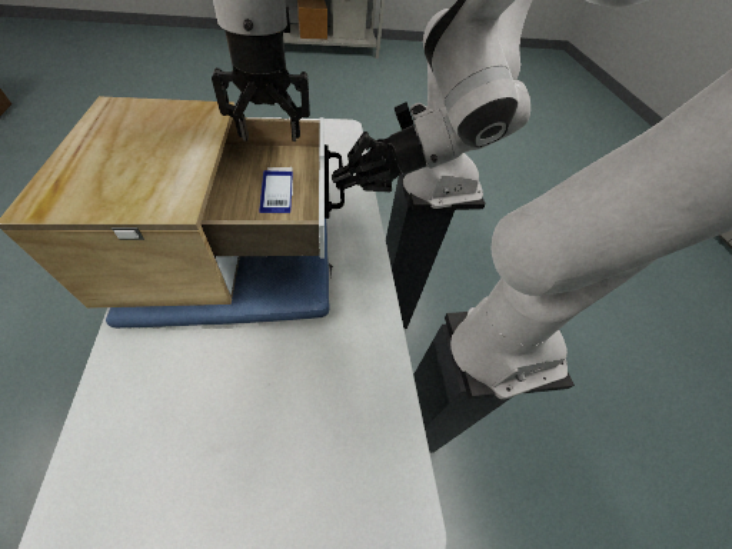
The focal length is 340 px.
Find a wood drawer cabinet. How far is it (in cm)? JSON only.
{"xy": [189, 203], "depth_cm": 49.5}
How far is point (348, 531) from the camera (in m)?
0.483
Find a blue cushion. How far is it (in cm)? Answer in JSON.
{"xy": [273, 290], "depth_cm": 66.5}
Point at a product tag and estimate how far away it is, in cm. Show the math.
Location: (273, 190)
Edge pixels: (261, 190), (293, 190)
Apparent span = 293 - 261 = 32 px
Real span ≈ 5.7 cm
Depth = focal length × real span / apparent span = 340 × 5.7 / 32 = 60.6 cm
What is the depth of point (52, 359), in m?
1.293
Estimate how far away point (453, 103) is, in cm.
48.0
